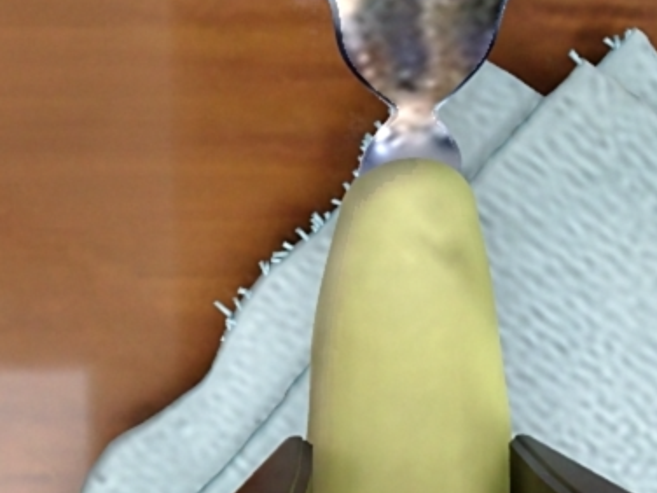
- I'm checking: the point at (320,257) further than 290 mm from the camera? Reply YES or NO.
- NO
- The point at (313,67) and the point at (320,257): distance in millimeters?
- 27 mm
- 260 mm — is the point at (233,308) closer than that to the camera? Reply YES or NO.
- YES
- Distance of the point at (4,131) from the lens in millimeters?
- 157 mm
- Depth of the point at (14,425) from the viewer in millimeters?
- 162 mm
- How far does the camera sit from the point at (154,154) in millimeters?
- 157 mm
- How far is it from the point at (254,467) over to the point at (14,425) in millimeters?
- 37 mm
